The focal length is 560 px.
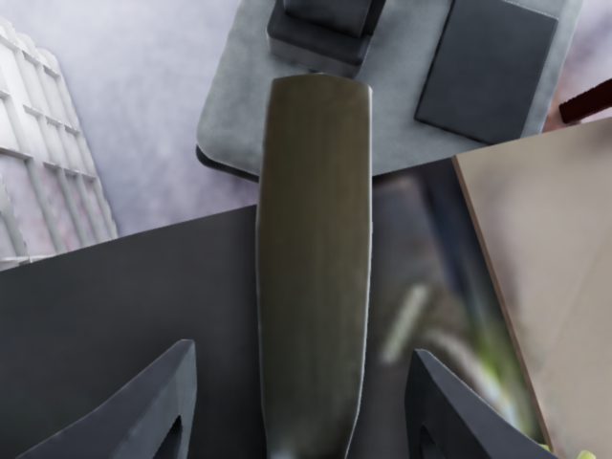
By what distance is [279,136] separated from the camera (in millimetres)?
122

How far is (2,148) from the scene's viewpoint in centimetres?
63.5

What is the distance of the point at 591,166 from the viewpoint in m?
0.128

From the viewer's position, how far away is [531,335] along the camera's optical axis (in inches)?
4.98

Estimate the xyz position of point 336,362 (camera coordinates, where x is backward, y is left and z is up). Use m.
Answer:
(-0.119, -0.006, -0.028)

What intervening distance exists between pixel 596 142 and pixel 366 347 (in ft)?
0.233

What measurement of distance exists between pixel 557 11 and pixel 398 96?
0.834 ft

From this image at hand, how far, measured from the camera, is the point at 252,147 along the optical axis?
2.543ft

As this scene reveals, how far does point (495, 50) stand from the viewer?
0.776 metres

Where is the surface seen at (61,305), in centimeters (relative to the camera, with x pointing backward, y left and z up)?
(-13.4, 5.8, -1.8)

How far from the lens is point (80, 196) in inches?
34.71

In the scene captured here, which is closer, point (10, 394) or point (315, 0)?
point (10, 394)

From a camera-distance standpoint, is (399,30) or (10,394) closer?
(10,394)

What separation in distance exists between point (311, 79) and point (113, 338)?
7.6 centimetres

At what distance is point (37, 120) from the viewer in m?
0.816

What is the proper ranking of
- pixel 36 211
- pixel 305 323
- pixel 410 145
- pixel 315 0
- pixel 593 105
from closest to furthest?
pixel 305 323 → pixel 315 0 → pixel 36 211 → pixel 410 145 → pixel 593 105

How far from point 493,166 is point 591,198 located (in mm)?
24
